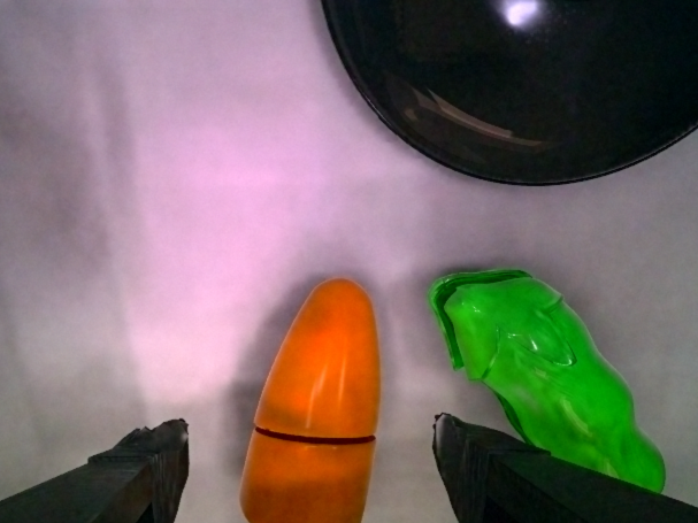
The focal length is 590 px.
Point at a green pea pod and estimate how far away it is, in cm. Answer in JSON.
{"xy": [569, 382], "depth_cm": 14.3}
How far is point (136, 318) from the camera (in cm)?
17.0
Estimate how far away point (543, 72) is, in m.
0.136
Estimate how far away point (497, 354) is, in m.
0.144
